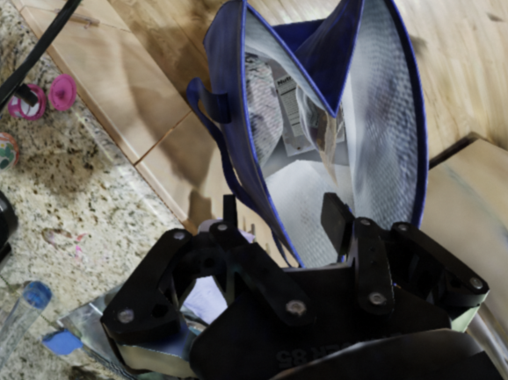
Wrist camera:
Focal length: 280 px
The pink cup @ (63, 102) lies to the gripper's left.
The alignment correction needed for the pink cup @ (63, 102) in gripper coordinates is 25.8 cm to the left and 6.0 cm up.
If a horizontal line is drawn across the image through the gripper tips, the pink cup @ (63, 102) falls above it.
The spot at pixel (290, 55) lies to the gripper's right.
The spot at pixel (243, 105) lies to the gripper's left.
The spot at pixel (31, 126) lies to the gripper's left.
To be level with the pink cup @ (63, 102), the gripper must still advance 21.1 cm.
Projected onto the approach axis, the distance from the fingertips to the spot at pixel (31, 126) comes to 21.7 cm.
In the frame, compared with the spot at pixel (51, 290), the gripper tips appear higher.
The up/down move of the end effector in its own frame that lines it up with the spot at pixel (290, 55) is 9.3 cm up.
